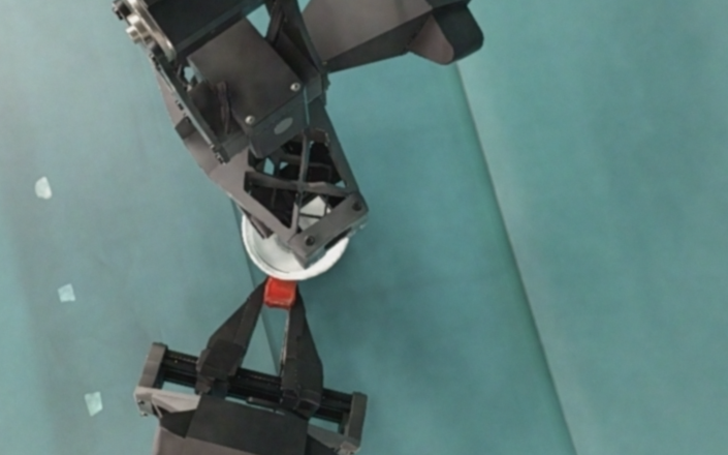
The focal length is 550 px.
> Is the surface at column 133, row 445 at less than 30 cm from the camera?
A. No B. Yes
A
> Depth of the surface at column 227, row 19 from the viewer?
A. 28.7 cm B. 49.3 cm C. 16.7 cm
C
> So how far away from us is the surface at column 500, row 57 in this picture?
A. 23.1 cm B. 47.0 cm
B
